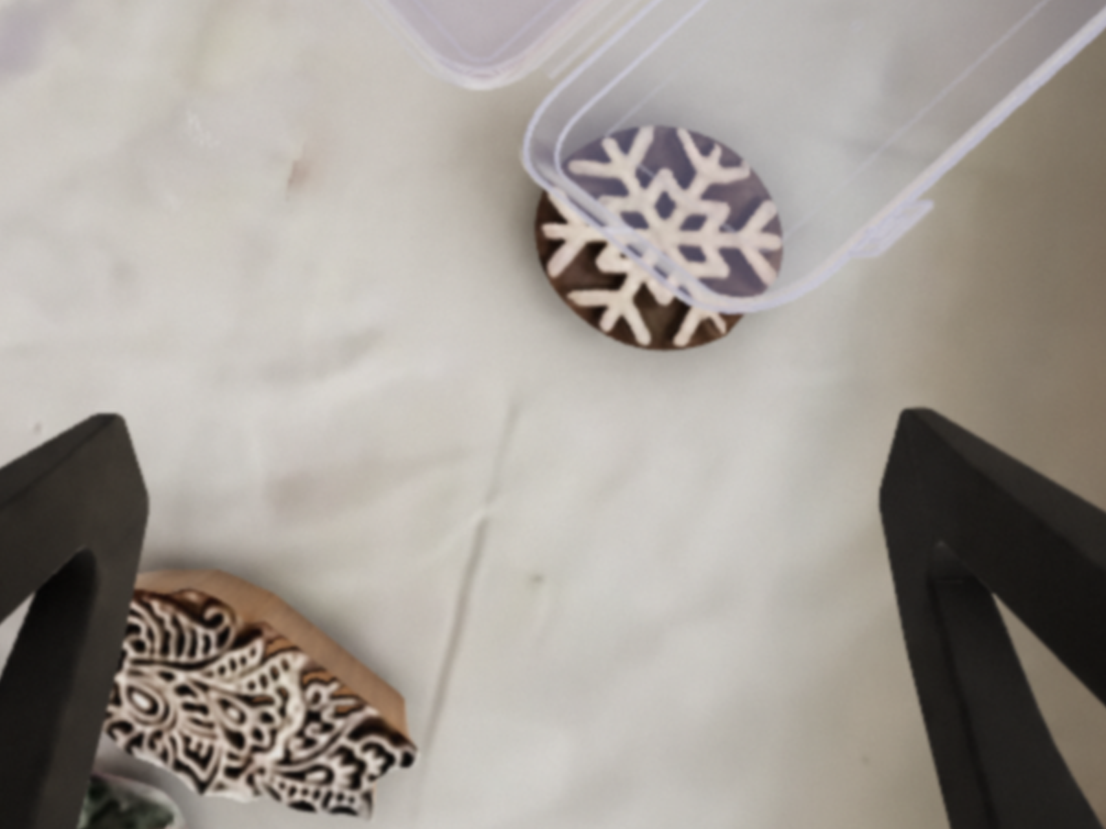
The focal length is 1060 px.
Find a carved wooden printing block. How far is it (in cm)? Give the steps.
Pixel: (207, 695)
Endpoints: (247, 802), (291, 607)
Apparent span = sqrt((291 - 247)^2 + (802 - 607)^2) = 200 px
Actual span ≈ 4.8 cm
Distance = focal length * actual span / apparent span = 1060 * 4.8 / 200 = 25.4 cm
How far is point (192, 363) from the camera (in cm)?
28.4
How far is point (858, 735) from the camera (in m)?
0.295
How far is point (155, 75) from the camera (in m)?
0.282
